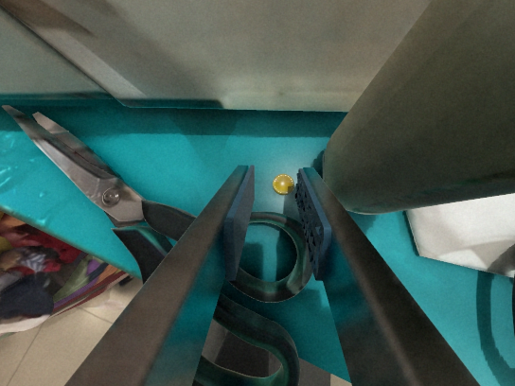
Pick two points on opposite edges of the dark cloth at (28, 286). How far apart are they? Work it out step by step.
True span ≈ 23.6 cm
Opposite edges: (21, 247), (35, 326)
Apparent span = √((35 - 21)² + (326 - 247)²) = 80 px
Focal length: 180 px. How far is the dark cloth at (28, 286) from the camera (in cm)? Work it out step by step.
Depth = focal length · true span / apparent span = 180 · 23.6 / 80 = 53.1 cm
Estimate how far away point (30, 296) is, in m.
0.516
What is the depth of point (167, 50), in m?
0.081
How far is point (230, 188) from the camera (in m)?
0.066
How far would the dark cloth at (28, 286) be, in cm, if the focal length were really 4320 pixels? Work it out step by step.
Depth = focal length · true span / apparent span = 4320 · 23.6 / 80 = 1274.4 cm
